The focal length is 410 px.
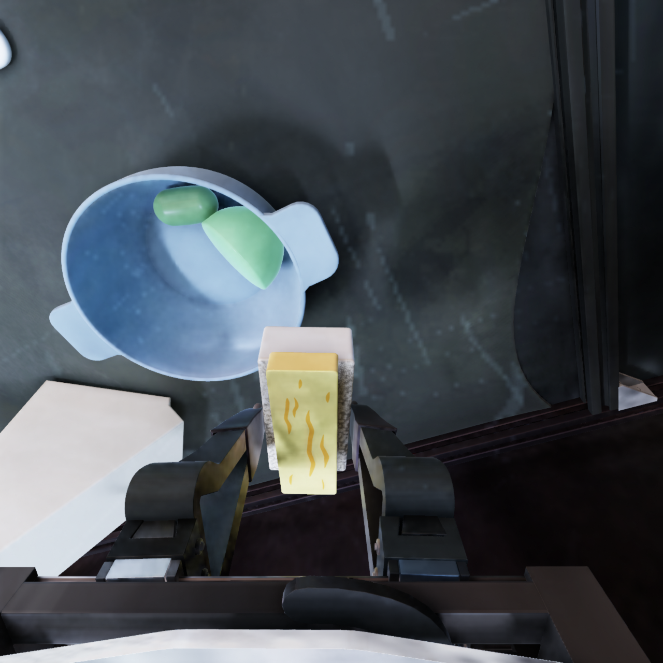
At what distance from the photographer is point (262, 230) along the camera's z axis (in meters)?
0.206

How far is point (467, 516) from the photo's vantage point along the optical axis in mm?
319

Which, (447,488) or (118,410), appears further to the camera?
(118,410)

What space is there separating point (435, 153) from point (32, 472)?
304mm

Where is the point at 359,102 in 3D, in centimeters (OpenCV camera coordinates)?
(1.4, -11.5, 20.3)

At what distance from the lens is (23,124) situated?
20.8 cm

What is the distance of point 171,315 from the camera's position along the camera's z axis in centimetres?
26.0

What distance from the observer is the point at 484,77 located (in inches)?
7.76

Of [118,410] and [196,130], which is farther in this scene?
[118,410]

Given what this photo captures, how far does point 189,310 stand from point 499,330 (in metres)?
0.214

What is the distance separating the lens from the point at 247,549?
37.5cm

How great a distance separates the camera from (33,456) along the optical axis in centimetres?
26.0

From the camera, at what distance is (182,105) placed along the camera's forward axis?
20.4cm

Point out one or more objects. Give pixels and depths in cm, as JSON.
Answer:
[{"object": "green capsule", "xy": [169, 207], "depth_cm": 21.2}, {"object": "yellow block", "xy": [317, 357], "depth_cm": 14.3}]

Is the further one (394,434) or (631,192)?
(631,192)

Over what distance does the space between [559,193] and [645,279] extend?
9.4 centimetres

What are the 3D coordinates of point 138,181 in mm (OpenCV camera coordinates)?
(-82, -64, 172)

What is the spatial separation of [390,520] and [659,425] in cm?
31.7
